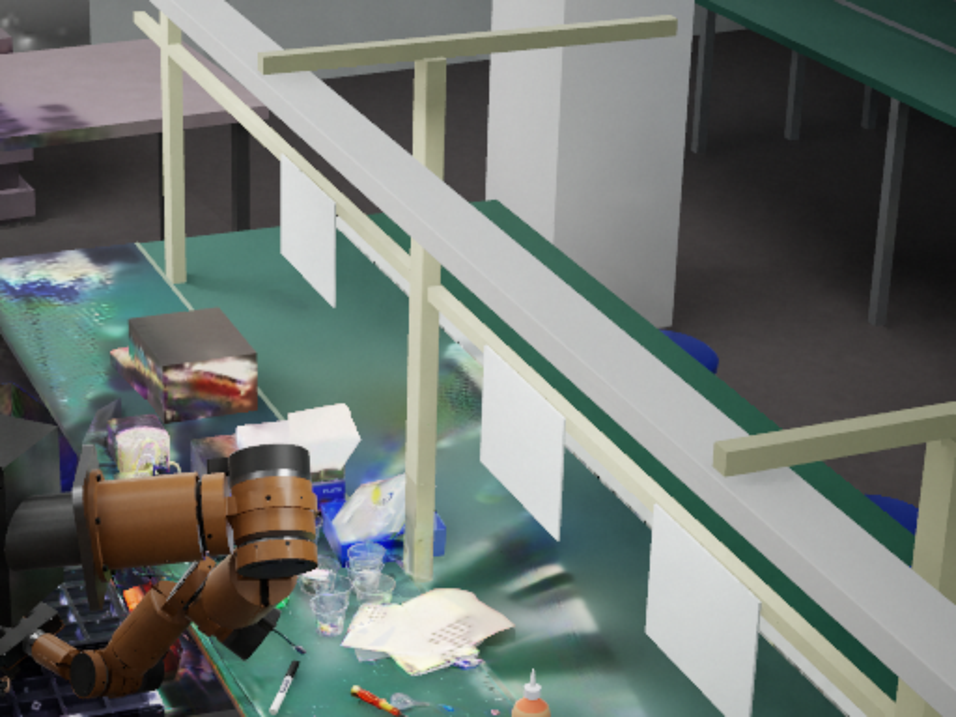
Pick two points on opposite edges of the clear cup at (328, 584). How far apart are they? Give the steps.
True size ≈ 6.7 cm
Endpoints: (314, 581), (350, 590)
Size in the image = sqrt((350 - 314)^2 + (590 - 581)^2) = 37 px
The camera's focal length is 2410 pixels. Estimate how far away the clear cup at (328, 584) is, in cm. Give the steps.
Depth = focal length * true size / size in the image = 2410 * 6.7 / 37 = 436.4 cm
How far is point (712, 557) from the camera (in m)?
3.284
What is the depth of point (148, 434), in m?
4.714
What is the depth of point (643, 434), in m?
2.746
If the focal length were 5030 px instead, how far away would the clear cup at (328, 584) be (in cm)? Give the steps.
Depth = focal length * true size / size in the image = 5030 * 6.7 / 37 = 910.8 cm
